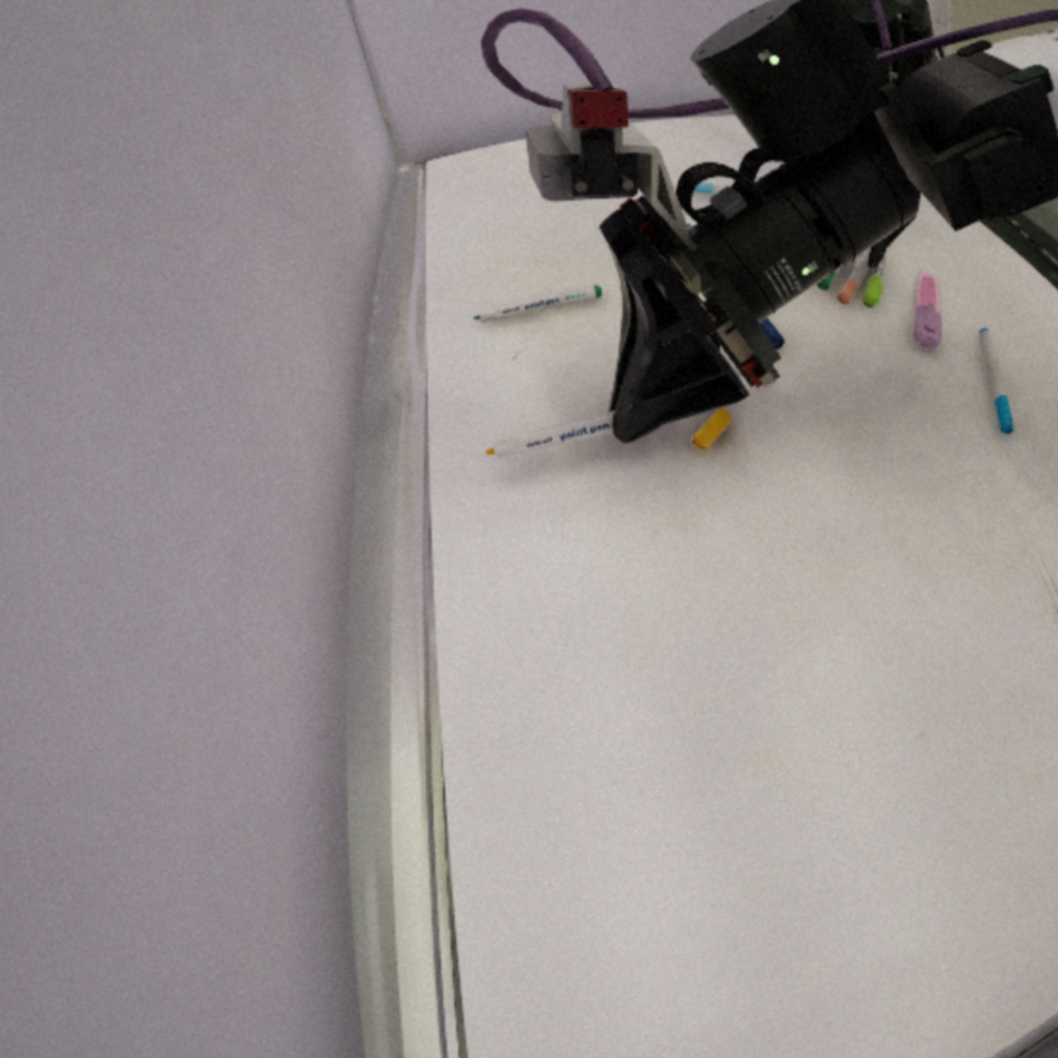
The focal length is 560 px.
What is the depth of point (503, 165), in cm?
68.8
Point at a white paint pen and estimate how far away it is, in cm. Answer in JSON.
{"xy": [512, 444], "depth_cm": 32.1}
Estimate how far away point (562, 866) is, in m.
0.218
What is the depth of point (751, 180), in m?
0.197
